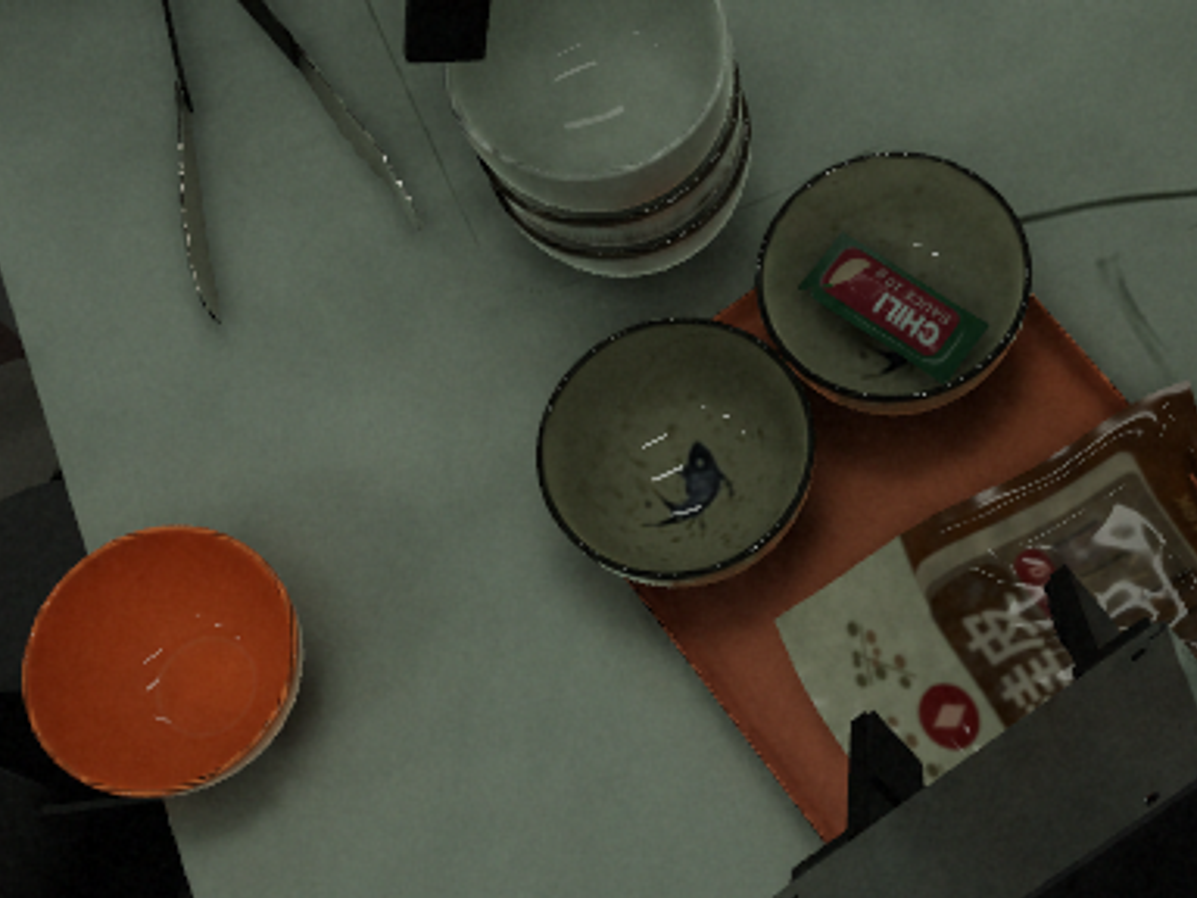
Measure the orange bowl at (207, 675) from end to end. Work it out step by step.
True size ≈ 11.7 cm
Edge pixels: (22, 661), (302, 661)
Apparent size = 302 - 22 = 280 px
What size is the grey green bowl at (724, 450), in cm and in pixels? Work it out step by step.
True size ≈ 11.5 cm
Edge pixels: (536, 452), (815, 452)
Apparent size = 815 - 536 = 279 px
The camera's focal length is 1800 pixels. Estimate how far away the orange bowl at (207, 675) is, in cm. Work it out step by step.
Distance = focal length · true size / apparent size = 1800 · 11.7 / 280 = 75.2 cm
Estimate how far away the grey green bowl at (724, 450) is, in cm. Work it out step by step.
Distance = focal length · true size / apparent size = 1800 · 11.5 / 279 = 74.2 cm
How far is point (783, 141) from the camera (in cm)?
83.4
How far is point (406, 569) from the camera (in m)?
0.787
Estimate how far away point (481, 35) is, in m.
0.655
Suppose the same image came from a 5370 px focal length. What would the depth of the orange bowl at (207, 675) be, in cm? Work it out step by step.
Distance = focal length · true size / apparent size = 5370 · 11.7 / 280 = 224.4 cm
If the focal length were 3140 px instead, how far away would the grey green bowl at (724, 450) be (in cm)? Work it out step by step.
Distance = focal length · true size / apparent size = 3140 · 11.5 / 279 = 129.4 cm
